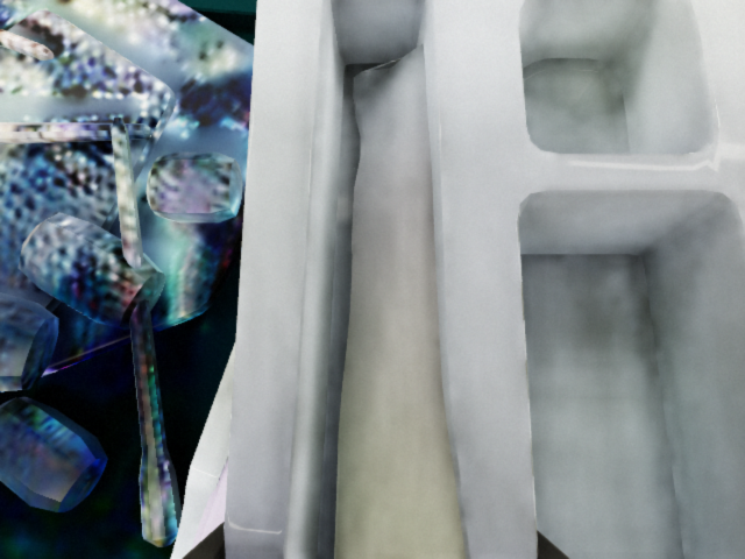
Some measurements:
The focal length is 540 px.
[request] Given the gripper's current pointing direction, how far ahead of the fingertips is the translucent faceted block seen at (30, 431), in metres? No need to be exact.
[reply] That'd be 0.10 metres.
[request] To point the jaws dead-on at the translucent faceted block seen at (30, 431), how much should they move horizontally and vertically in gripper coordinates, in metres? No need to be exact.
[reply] Move 0.13 metres left and 0.04 metres down.
